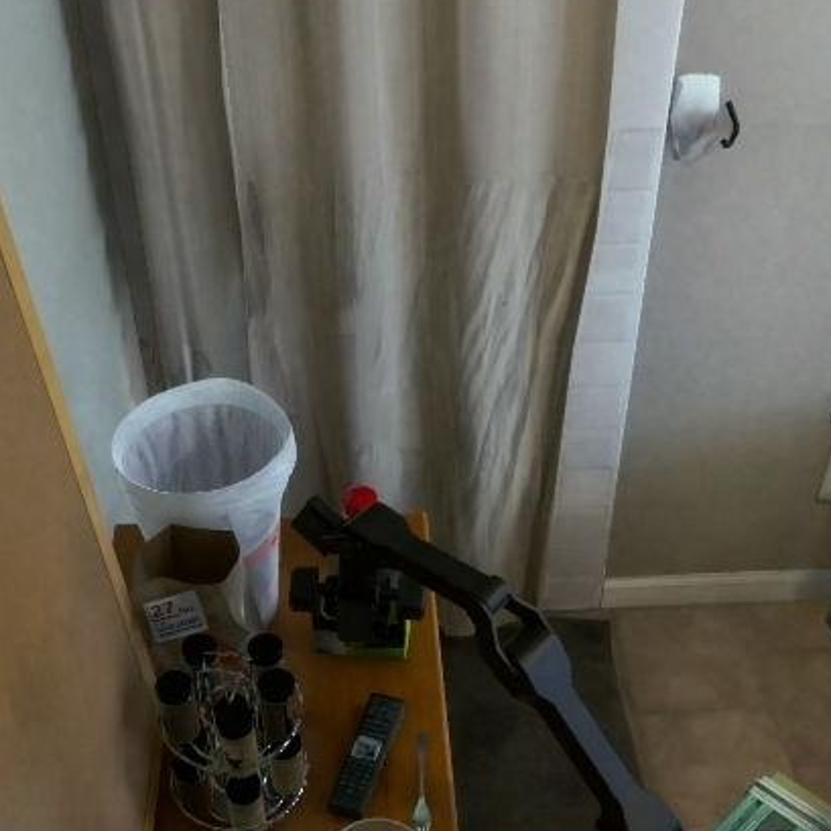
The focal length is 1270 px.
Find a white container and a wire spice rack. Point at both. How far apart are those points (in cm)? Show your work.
White container: pixel (228, 431), depth ~ 180.9 cm
Wire spice rack: pixel (269, 793), depth ~ 165.0 cm
Difference across the image ~ 48.3 cm
Depth difference = 180.9 - 165.0 = 15.9 cm
Total distance = sqrt(difference across the image**2 + depth difference**2) = sqrt(48.3**2 + 15.9**2) = 50.8 cm
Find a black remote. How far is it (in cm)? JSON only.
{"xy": [354, 789], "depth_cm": 162.8}
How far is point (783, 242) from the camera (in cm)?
241.0
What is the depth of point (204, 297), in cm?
227.2
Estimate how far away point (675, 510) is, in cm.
287.3
